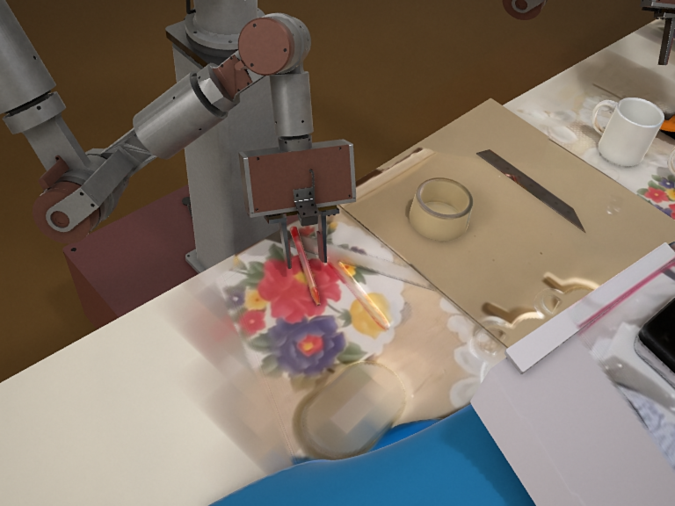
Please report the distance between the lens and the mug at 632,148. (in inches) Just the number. 46.5
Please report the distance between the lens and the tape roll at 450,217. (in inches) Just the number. 40.3
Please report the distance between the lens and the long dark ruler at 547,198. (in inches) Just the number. 44.9
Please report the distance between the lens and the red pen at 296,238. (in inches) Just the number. 40.4
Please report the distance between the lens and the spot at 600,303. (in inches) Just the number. 27.0
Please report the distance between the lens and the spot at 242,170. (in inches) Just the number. 36.3
